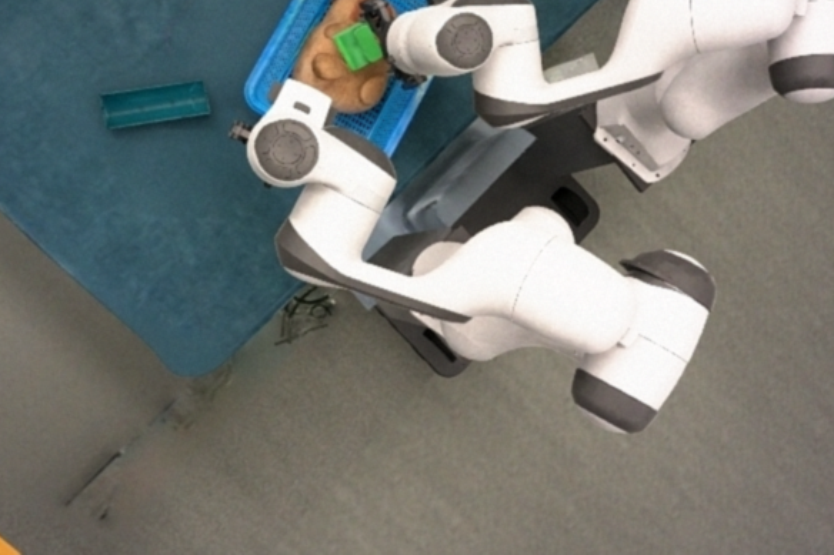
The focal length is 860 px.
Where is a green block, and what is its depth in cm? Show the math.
Location: (356, 46)
Endpoints: (348, 27), (368, 63)
Size in the image = √((368 - 348)² + (63 - 27)²) = 41 px
Physical size ≈ 6.7 cm
Distance = focal length · physical size / size in the image = 860 · 6.7 / 41 = 140.5 cm
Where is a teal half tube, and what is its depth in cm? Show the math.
Location: (119, 102)
Endpoints: (102, 111), (206, 95)
Size in the image = √((206 - 102)² + (111 - 95)²) = 105 px
Physical size ≈ 17.2 cm
Distance = focal length · physical size / size in the image = 860 · 17.2 / 105 = 140.9 cm
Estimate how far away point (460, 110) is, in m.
1.622
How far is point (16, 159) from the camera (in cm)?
140.3
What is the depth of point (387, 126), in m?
1.522
